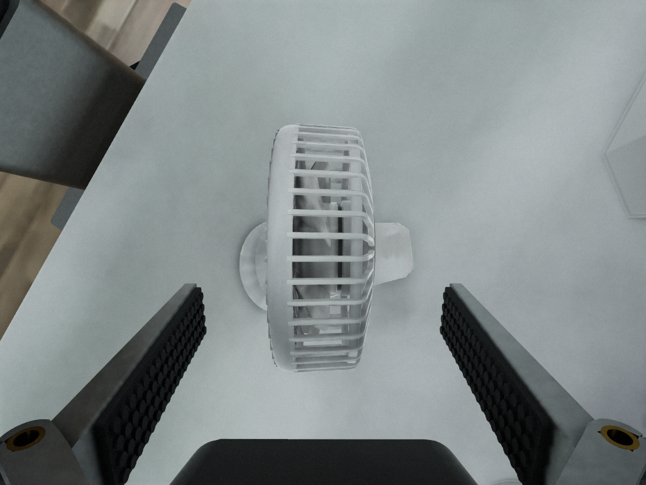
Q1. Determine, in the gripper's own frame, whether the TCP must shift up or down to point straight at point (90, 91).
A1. Up

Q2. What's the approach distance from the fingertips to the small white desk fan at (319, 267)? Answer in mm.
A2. 35 mm

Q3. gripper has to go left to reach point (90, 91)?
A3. Yep

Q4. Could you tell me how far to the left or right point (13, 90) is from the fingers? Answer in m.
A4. Left 0.237 m

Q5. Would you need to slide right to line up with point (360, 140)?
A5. Yep

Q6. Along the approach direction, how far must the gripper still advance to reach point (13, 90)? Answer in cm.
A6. 17.4 cm

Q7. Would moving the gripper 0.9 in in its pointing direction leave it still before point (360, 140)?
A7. Yep

